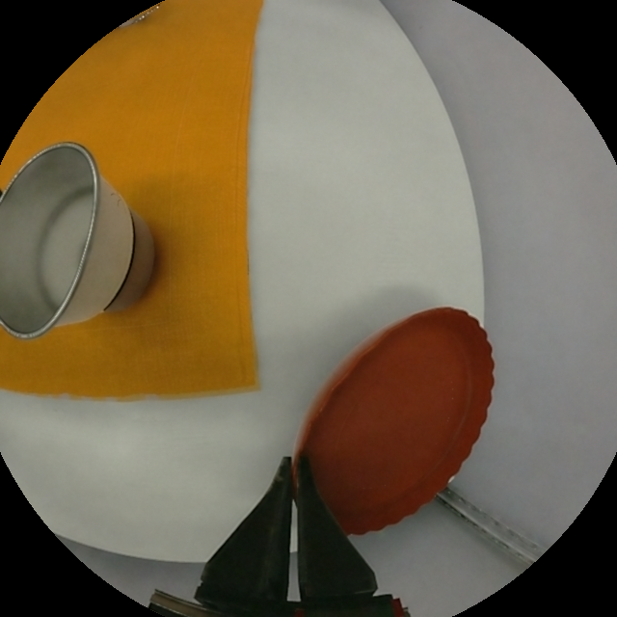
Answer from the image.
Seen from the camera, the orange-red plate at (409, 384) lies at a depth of fourteen centimetres.
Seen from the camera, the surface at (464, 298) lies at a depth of twenty-two centimetres.
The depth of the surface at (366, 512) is thirteen centimetres.
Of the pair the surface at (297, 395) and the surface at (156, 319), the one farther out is the surface at (297, 395).
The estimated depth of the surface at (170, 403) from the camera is thirteen centimetres.
